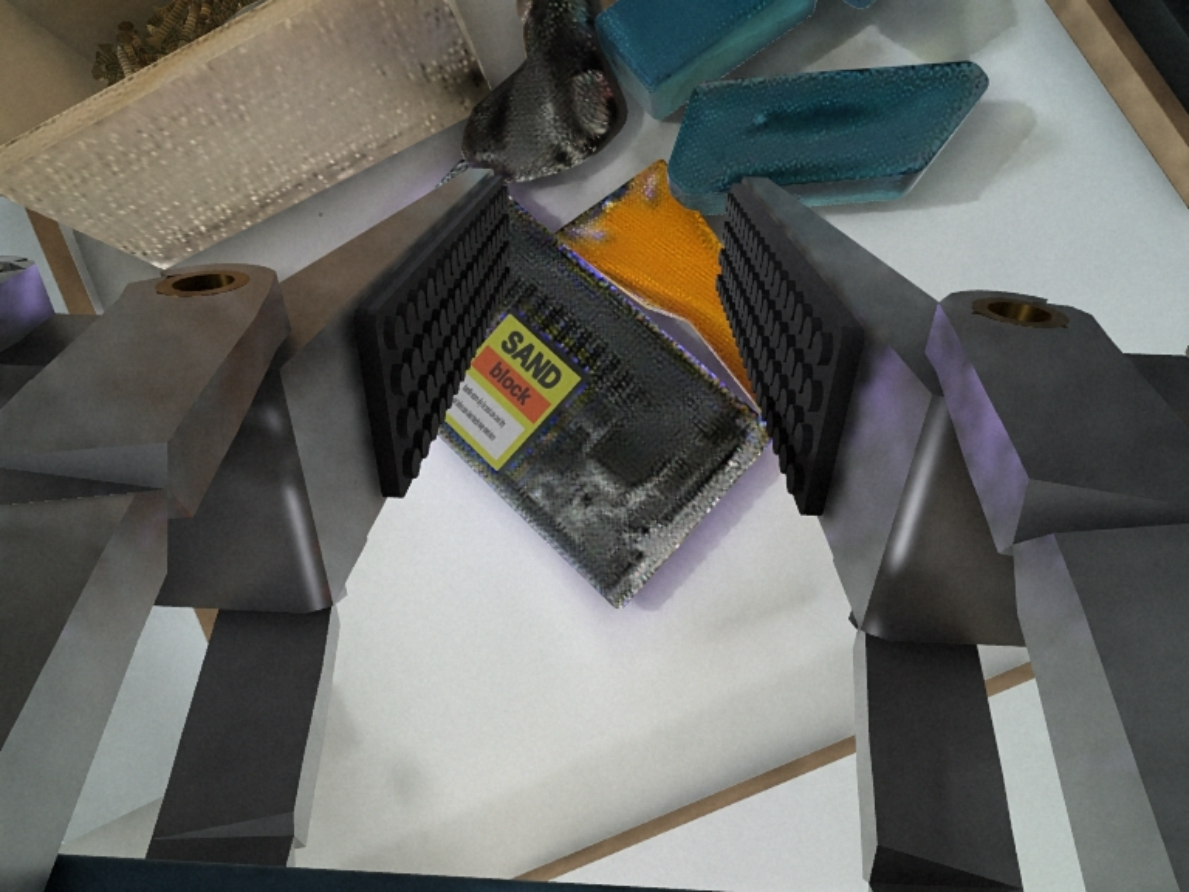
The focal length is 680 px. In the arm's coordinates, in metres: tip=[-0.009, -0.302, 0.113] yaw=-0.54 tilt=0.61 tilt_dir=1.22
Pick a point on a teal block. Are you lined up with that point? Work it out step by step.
Teal block: pixel (740, 127)
Spot straight below the gripper: (658, 365)
Offset right in the image ≈ 0.026 m
Offset up in the image ≈ 0.082 m
Image right, in the arm's axes = (cos(yaw), sin(yaw)) = (cos(-0.54), sin(-0.54)) = (0.858, -0.514)
Image up, in the arm's axes = (-sin(yaw), cos(yaw)) = (0.514, 0.858)
Move = offset right * image right + offset up * image up = 0.026 * (0.858, -0.514) + 0.082 * (0.514, 0.858) = (0.064, 0.057) m
Goal = tip + move = (-0.009, -0.302) + (0.064, 0.057) = (0.055, -0.245) m
Distance to move = sqrt(0.064^2 + 0.057^2) = 0.086 m
Lined up (within 0.02 m)? 0.086 >= 0.02, so no
